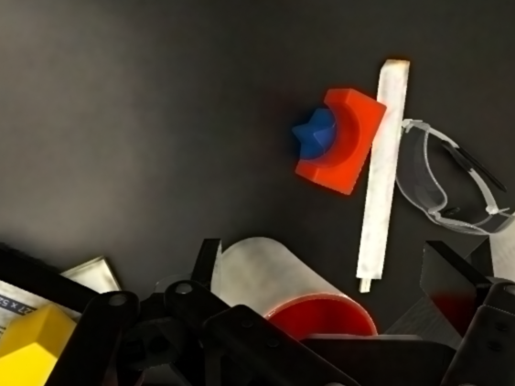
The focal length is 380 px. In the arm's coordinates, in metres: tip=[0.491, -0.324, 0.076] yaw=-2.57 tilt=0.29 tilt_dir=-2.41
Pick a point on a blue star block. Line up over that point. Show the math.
Blue star block: at (321, 131)
Where the gripper would land: (243, 184)
Error right in the picture ≈ 0.044 m
Error up in the picture ≈ 0.043 m
Picture right, in the arm's axes = (cos(yaw), sin(yaw)) = (cos(-2.57), sin(-2.57)) = (-0.841, -0.541)
Picture up, in the arm's axes = (-sin(yaw), cos(yaw)) = (0.541, -0.841)
Move = error right × picture right + error up × picture up = 0.044 × (-0.841, -0.541) + 0.043 × (0.541, -0.841) = (-0.014, -0.060) m
Target = tip + move = (0.491, -0.324) + (-0.014, -0.060) = (0.477, -0.384) m
Distance to move = √((-0.014)² + (-0.060)²) = 0.062 m
Lined up before the move (within 0.02 m)? 0.062 ≥ 0.02, so no
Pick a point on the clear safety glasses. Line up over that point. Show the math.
Clear safety glasses: at (431, 197)
Where the gripper would land: (243, 184)
Error right in the picture ≈ 0.148 m
Error up in the picture ≈ -0.013 m
Picture right, in the arm's axes = (cos(yaw), sin(yaw)) = (cos(-2.57), sin(-2.57)) = (-0.841, -0.541)
Picture up, in the arm's axes = (-sin(yaw), cos(yaw)) = (0.541, -0.841)
Move = error right × picture right + error up × picture up = 0.148 × (-0.841, -0.541) + (-0.013) × (0.541, -0.841) = (-0.132, -0.069) m
Target = tip + move = (0.491, -0.324) + (-0.132, -0.069) = (0.359, -0.393) m
Distance to move = √((-0.132)² + (-0.069)²) = 0.149 m
Lined up before the move (within 0.02 m)? 0.149 ≥ 0.02, so no
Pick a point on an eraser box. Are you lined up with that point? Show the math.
Eraser box: at (4, 274)
Where the gripper would land: (243, 184)
Error right in the picture ≈ -0.159 m
Error up in the picture ≈ -0.039 m
Picture right, in the arm's axes = (cos(yaw), sin(yaw)) = (cos(-2.57), sin(-2.57)) = (-0.841, -0.541)
Picture up, in the arm's axes = (-sin(yaw), cos(yaw)) = (0.541, -0.841)
Move = error right × picture right + error up × picture up = -0.159 × (-0.841, -0.541) + (-0.039) × (0.541, -0.841) = (0.113, 0.119) m
Target = tip + move = (0.491, -0.324) + (0.113, 0.119) = (0.604, -0.205) m
Distance to move = √(0.113² + 0.119²) = 0.164 m
Lined up (within 0.02 m)? 0.164 ≥ 0.02, so no
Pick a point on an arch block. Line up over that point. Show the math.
Arch block: at (344, 168)
Where the gripper would land: (243, 184)
Error right in the picture ≈ 0.047 m
Error up in the picture ≈ 0.022 m
Picture right, in the arm's axes = (cos(yaw), sin(yaw)) = (cos(-2.57), sin(-2.57)) = (-0.841, -0.541)
Picture up, in the arm's axes = (-sin(yaw), cos(yaw)) = (0.541, -0.841)
Move = error right × picture right + error up × picture up = 0.047 × (-0.841, -0.541) + 0.022 × (0.541, -0.841) = (-0.028, -0.044) m
Target = tip + move = (0.491, -0.324) + (-0.028, -0.044) = (0.463, -0.368) m
Distance to move = √((-0.028)² + (-0.044)²) = 0.052 m
Lined up before the move (within 0.02 m)? 0.052 ≥ 0.02, so no
